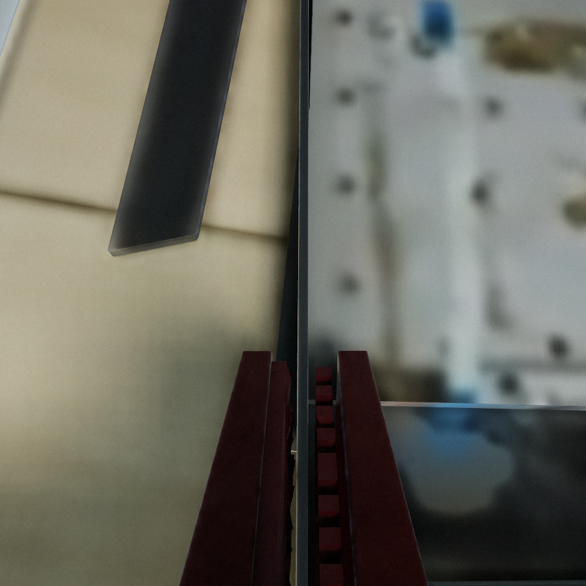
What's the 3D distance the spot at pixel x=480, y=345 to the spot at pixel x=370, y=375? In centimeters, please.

Approximately 3.1 cm

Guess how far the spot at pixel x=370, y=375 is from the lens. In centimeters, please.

Approximately 7.6 cm

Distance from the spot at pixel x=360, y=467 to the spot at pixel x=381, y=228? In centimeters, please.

Approximately 5.3 cm

